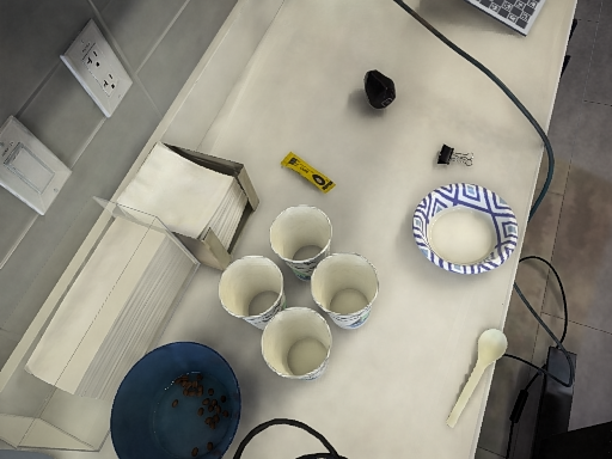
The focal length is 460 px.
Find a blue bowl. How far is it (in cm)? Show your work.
Position in the image: (151, 384)
Opposite edges: (113, 400), (241, 400)
Apparent size = 241 − 113 = 128 px
Actual size ≈ 17.2 cm
Distance = focal length × actual size / apparent size = 460 × 17.2 / 128 = 61.8 cm
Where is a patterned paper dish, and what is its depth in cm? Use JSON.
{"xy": [448, 212], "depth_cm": 74.7}
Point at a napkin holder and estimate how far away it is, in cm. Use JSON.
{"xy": [212, 244], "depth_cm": 68.7}
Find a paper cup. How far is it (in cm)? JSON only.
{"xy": [305, 336], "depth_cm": 67.3}
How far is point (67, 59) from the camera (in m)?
0.575
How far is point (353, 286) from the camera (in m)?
0.693
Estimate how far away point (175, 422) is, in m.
0.655
